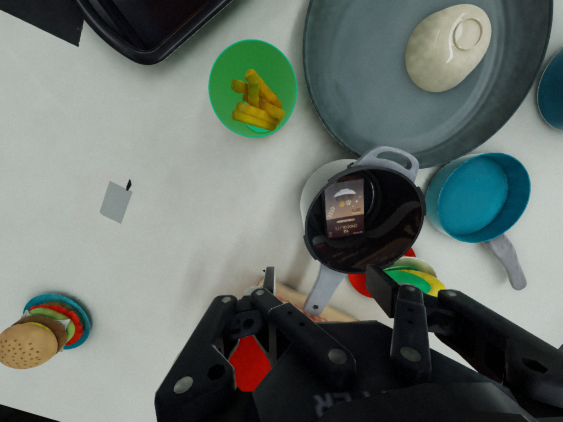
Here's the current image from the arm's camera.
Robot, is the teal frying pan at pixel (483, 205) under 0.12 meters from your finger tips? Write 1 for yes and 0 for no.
0
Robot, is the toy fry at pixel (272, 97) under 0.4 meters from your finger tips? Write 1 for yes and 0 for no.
1
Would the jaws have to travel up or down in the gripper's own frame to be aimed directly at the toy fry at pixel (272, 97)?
up
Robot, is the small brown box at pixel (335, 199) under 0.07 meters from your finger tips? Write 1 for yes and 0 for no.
0
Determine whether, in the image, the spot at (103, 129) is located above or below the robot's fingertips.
above
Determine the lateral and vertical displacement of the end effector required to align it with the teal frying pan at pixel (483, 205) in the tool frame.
0.244 meters right; 0.042 meters up
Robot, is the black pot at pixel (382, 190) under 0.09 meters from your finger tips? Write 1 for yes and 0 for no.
0
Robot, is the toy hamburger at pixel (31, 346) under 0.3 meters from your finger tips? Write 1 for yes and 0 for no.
0
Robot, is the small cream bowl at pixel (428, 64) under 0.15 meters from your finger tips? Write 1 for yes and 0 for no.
0
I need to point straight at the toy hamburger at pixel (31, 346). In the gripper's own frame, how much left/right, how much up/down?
0.348 meters left; 0.133 meters down
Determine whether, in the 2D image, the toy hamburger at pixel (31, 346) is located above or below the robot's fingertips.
below
